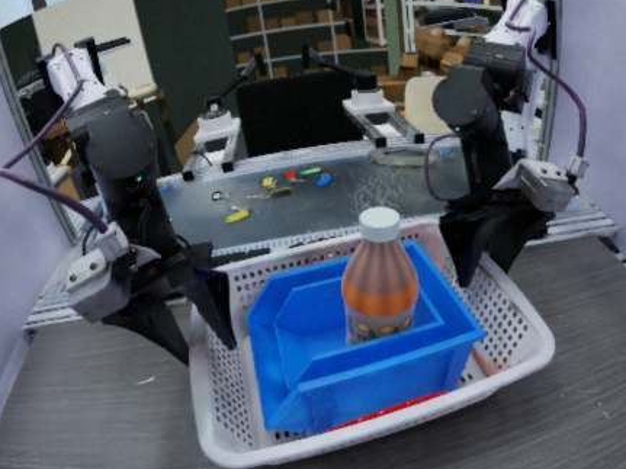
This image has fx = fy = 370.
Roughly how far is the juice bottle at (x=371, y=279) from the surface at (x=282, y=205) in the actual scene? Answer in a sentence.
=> Between the juice bottle at (x=371, y=279) and the surface at (x=282, y=205), the distance is 47.4cm.
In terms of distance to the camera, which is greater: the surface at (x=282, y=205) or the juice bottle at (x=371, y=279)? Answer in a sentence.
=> Given the surface at (x=282, y=205) and the juice bottle at (x=371, y=279), the farther one from the lens is the surface at (x=282, y=205).
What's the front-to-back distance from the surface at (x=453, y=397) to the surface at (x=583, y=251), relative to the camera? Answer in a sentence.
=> Seen from the camera, the surface at (x=583, y=251) lies further off than the surface at (x=453, y=397) by about 28.3cm.
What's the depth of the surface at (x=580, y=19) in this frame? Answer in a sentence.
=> Looking through the camera, the surface at (x=580, y=19) is about 56.9cm away.
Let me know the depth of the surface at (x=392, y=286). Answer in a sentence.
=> In this image, the depth of the surface at (x=392, y=286) is roughly 33.4cm.
